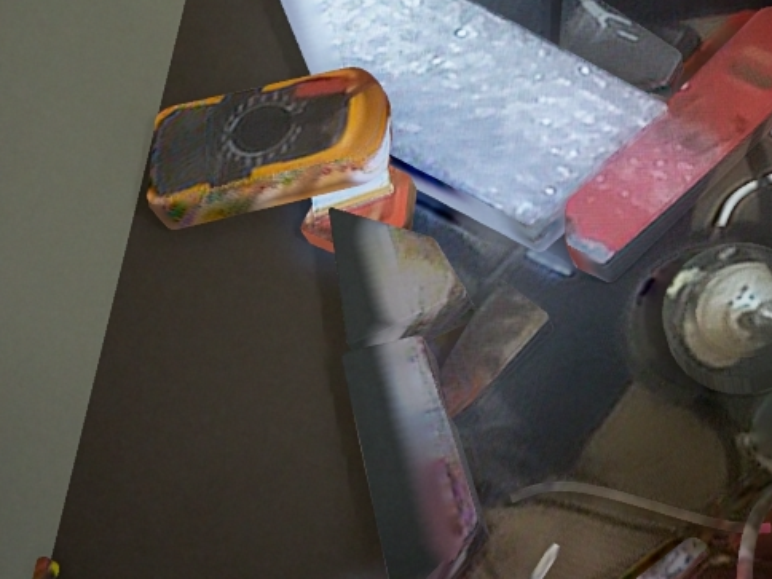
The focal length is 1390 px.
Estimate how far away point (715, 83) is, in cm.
68.3
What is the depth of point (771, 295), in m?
0.61
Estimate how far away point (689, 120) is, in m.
0.67
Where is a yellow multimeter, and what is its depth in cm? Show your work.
Pixel: (201, 141)
Opposite edges: (150, 173), (390, 119)
Size in the image = √((390 - 150)² + (173 - 119)²) = 246 px
Physical size ≈ 12.8 cm
Distance from the camera = focal length × physical size / size in the image = 1390 × 12.8 / 246 = 72.3 cm
